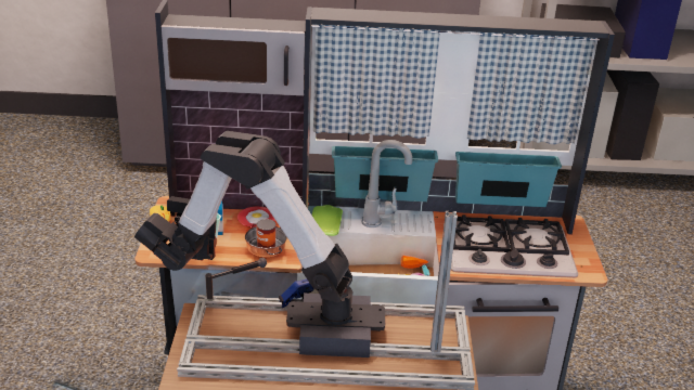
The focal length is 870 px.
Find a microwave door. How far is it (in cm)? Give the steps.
Position in the image: (236, 73)
Opposite edges: (163, 57), (304, 63)
Size in pixels = sqrt((304 - 163)**2 + (63 - 57)**2) = 141 px
Physical size ~ 31.5 cm
Depth = focal length * physical size / size in pixels = 870 * 31.5 / 141 = 194.4 cm
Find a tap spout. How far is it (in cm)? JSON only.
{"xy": [398, 145], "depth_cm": 204.0}
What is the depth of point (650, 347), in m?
2.622
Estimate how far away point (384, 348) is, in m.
1.738
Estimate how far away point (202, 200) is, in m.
1.717
